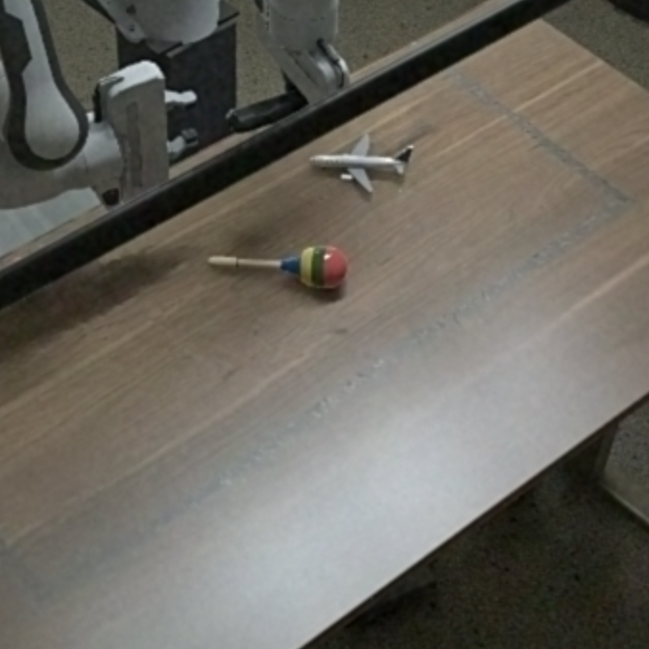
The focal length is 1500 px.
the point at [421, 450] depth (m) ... 1.88
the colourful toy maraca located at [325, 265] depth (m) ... 2.02
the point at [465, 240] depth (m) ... 2.13
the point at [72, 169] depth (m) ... 1.88
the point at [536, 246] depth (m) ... 2.13
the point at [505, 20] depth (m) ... 1.04
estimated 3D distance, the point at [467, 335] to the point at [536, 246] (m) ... 0.20
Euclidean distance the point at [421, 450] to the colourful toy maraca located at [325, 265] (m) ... 0.30
